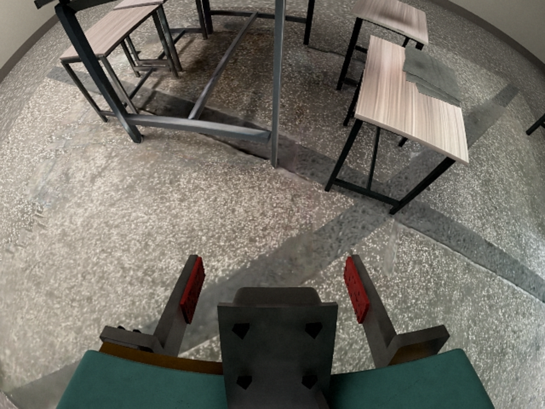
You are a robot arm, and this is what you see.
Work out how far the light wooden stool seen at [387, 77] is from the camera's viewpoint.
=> 56.1cm
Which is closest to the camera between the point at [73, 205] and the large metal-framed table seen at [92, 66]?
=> The large metal-framed table seen at [92, 66]
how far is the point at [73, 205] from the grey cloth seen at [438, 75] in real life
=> 144.6cm
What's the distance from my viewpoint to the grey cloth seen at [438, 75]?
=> 57.7cm
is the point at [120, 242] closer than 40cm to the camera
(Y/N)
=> N
